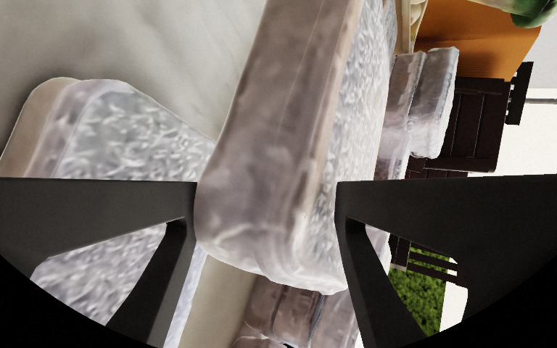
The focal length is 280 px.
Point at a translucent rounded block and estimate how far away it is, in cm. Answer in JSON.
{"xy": [428, 134], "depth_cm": 38.0}
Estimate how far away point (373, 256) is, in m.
0.07
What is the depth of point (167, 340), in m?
0.15
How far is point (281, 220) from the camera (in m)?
0.08
